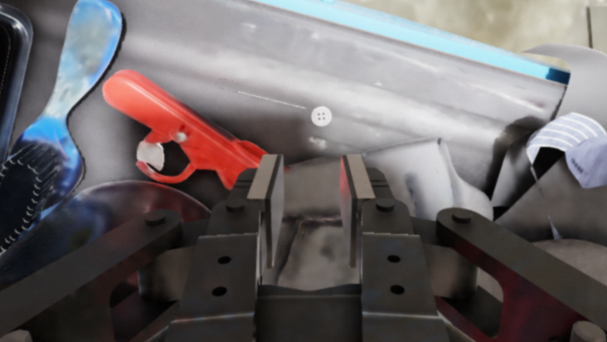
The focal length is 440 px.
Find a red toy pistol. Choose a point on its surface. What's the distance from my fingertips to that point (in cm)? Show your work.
Where the fingertips would meet: at (311, 188), depth: about 15.3 cm
Red toy pistol: at (167, 110), depth: about 22.5 cm
Forward = object depth - fingertip depth = 22.5 - 15.3 = 7.2 cm
Right of the fingertips: about -7.7 cm
Down from the fingertips: about -2.8 cm
Straight-line distance = sqrt(forward^2 + right^2 + down^2) = sqrt(7.2^2 + (-7.7)^2 + (-2.8)^2) = 10.9 cm
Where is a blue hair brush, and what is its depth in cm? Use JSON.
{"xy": [19, 207], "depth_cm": 22.6}
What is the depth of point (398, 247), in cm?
8.8
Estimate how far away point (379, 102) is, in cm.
24.7
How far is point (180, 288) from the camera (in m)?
0.107
